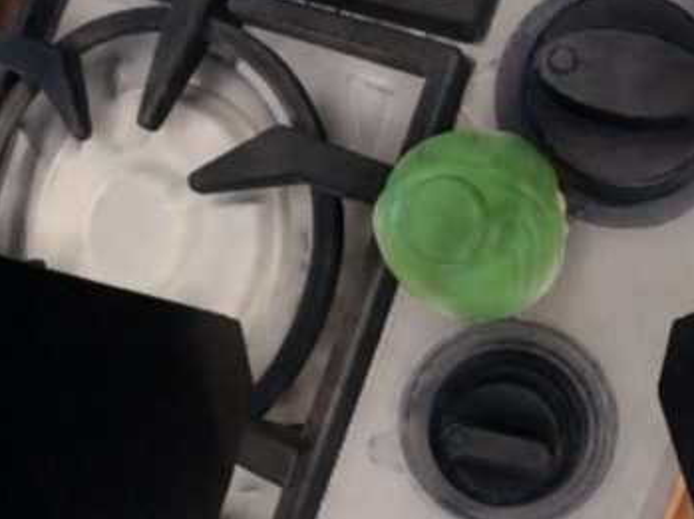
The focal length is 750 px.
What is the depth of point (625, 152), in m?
0.153
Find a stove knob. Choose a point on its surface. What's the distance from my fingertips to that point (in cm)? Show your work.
Where the fingertips would meet: pixel (457, 357), depth ≈ 8.3 cm
Stove knob: pixel (500, 448), depth ≈ 13.9 cm
Forward = object depth - fingertip depth = 13.9 - 8.3 = 5.6 cm
Right of the fingertips ≈ 1.0 cm
Down from the fingertips ≈ 3.3 cm
Straight-line distance = √(forward² + right² + down²) = √(5.6² + 1.0² + 3.3²) = 6.6 cm
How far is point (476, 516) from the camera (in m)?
0.157
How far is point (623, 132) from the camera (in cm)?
15.3
